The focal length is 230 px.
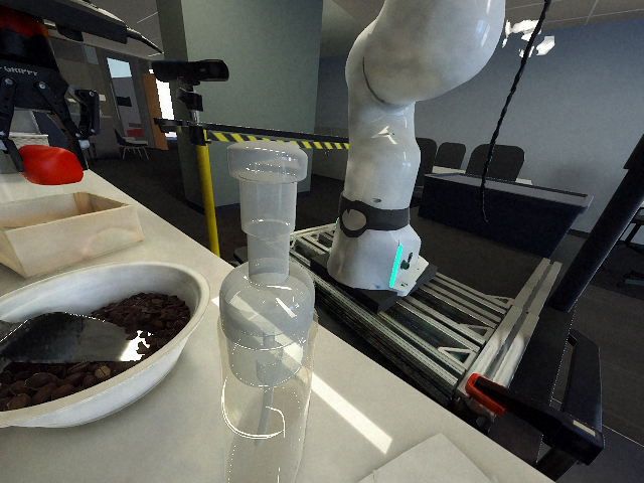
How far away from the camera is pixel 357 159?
13.33 inches

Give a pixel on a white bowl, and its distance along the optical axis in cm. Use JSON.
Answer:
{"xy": [136, 381], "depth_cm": 15.1}

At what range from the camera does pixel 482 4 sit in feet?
0.648

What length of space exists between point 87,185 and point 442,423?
93.3 cm

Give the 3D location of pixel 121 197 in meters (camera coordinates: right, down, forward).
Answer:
(-0.502, -0.110, 0.588)

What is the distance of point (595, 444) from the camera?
196mm

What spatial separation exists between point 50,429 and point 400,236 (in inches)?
15.75

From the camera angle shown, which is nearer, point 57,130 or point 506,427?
point 506,427

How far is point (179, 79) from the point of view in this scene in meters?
0.461

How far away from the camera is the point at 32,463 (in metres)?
0.139

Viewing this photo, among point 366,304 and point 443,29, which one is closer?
point 443,29

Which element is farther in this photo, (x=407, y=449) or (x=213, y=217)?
(x=213, y=217)

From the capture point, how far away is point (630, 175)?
0.385 meters

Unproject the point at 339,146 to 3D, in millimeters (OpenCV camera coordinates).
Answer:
(150, -812, 2006)

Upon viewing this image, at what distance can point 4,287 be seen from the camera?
10.54 inches

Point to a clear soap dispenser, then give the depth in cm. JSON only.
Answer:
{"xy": [270, 451], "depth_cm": 11.1}

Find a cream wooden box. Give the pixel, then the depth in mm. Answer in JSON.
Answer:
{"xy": [79, 232], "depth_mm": 315}

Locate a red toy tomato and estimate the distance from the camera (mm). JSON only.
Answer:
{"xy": [56, 170], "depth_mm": 307}

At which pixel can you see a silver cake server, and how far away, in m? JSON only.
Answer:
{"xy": [64, 343], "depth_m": 0.177}

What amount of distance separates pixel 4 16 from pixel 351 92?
381mm

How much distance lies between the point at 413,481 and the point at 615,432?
1641 millimetres

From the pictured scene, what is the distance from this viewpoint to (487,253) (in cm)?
72.2
